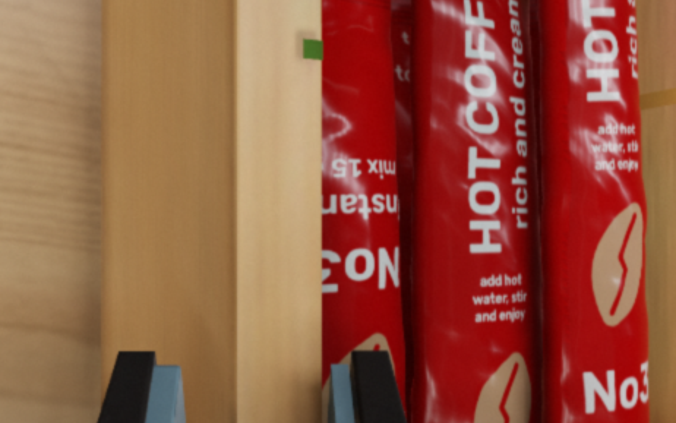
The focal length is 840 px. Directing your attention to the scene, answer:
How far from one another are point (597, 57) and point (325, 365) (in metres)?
0.061

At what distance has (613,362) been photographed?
0.127 meters

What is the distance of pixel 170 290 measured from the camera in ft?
0.399

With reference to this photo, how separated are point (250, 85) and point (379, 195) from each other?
0.030 meters

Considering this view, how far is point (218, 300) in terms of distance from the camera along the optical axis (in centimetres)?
10.3

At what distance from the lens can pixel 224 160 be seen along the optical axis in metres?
0.102

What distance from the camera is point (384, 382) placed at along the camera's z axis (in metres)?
0.092

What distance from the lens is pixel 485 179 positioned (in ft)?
0.418

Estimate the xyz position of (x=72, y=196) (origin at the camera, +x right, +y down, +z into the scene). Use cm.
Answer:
(-5.4, -0.3, 16.5)

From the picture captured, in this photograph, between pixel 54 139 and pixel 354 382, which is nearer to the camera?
pixel 354 382

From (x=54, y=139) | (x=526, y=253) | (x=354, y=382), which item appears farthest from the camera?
(x=54, y=139)

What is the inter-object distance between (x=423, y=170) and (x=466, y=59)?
0.71 inches

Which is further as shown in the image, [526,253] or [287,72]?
[526,253]

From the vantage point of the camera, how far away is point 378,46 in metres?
0.128

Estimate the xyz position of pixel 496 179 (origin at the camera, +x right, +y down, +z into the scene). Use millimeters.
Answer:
(24, -5, 129)

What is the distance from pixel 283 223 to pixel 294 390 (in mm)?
20

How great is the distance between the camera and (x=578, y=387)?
0.412 feet
